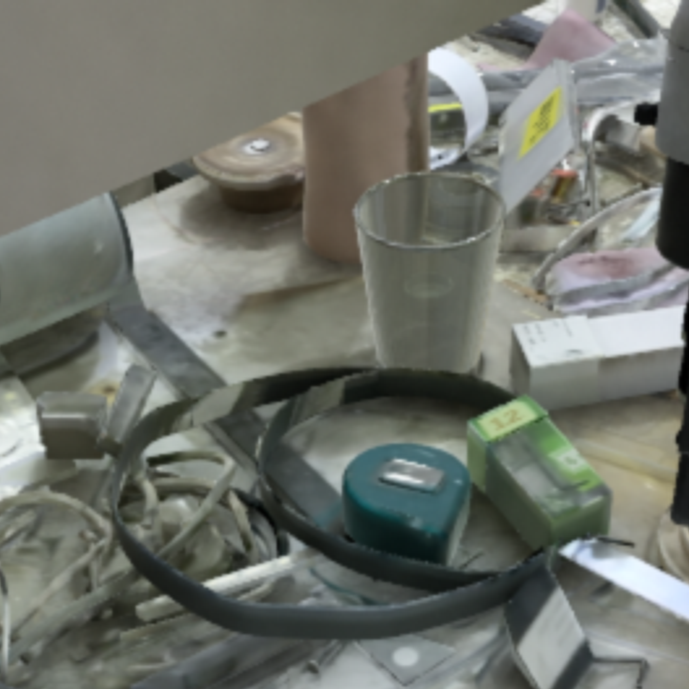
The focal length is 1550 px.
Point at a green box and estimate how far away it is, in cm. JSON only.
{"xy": [554, 471], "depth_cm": 75.4}
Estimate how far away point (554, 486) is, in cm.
74.5
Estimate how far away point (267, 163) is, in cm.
101.9
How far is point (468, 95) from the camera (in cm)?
115.4
